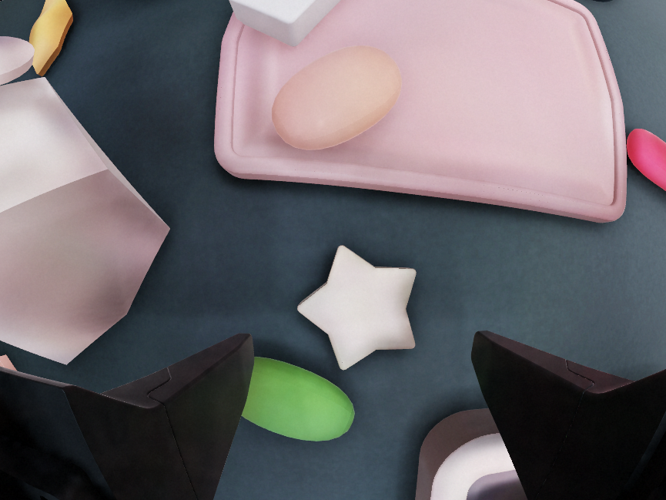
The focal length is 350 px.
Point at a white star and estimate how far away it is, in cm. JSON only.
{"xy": [369, 296], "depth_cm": 14.7}
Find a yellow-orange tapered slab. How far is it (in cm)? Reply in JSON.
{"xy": [58, 10], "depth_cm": 14.4}
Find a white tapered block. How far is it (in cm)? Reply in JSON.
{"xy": [8, 222], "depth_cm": 6.7}
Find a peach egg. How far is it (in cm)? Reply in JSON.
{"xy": [336, 115], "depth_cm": 12.3}
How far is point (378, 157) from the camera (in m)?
0.151
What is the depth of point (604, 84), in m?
0.149
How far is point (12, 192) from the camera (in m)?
0.066
